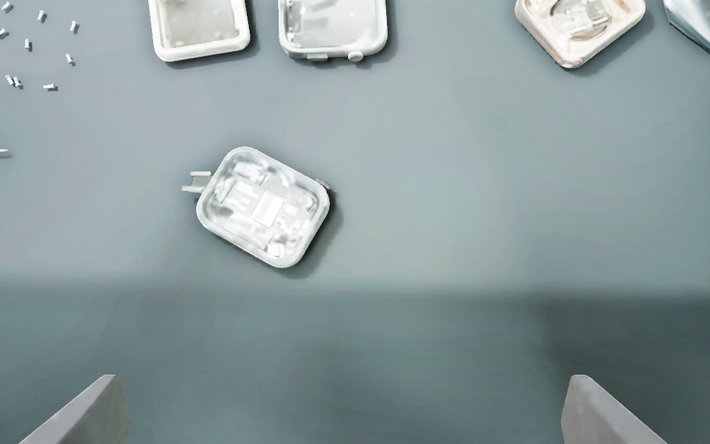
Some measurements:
- Give an estimate of the distance between point 19,359 and the small rounded rectangular case located at 291,212.
A) 121 millimeters B) 489 millimeters C) 982 millimeters D) 244 millimeters
- A
- Estimate how far from the lens the small rounded rectangular case located at 291,212 is.
A) 255 millimeters B) 153 millimeters
- A
- the camera and point 19,359 less than 400 millimeters apart?
A) No B) Yes
- B
- Measure how far point 168,41 and point 688,207 are from each other.
A) 218 millimeters B) 430 millimeters
- A
- What depth would a depth sensor at the camera report for point 647,224?
A) 260 millimeters B) 126 millimeters
- A
- Can you measure point 647,224 to point 31,63?
A) 369 millimeters B) 124 millimeters C) 178 millimeters D) 256 millimeters
- D
- How far away from the viewer does point 168,41 sit?
A) 275 millimeters B) 151 millimeters
- A
- How far into the scene is point 688,207, counting from the camera?
A) 522 millimeters B) 262 millimeters
- B
